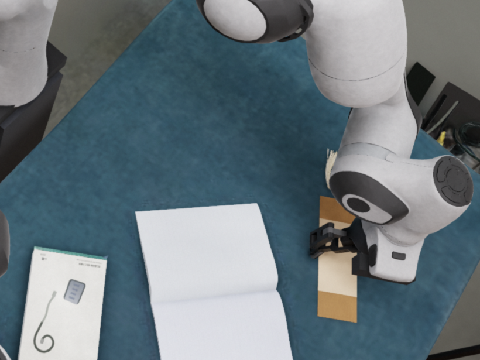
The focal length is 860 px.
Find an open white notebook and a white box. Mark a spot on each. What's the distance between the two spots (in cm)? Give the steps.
Open white notebook: at (200, 336), depth ≈ 128.1 cm
White box: at (64, 302), depth ≈ 122.5 cm
Difference across the image ≈ 20.4 cm
Depth difference = 128.1 - 122.5 = 5.6 cm
Distance = √(difference across the image² + depth difference²) = √(20.4² + 5.6²) = 21.2 cm
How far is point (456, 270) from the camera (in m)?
1.464
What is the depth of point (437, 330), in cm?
141.0
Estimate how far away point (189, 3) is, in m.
1.513
